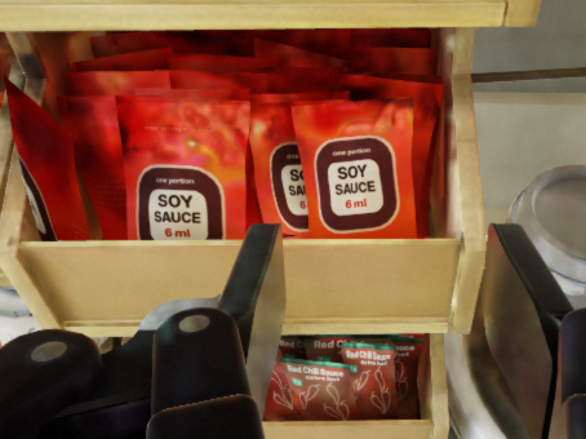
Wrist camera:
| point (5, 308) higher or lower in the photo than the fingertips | lower |
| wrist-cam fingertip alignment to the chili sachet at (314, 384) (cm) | 2.8 to the left and 12.8 down |
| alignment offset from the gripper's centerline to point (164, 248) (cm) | 7.2 to the left and 2.6 down |
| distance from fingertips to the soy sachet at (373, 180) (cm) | 8.1 |
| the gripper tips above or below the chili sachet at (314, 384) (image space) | above |
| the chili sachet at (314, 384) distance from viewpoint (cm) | 28.7 |
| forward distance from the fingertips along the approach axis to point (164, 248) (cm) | 5.9 |
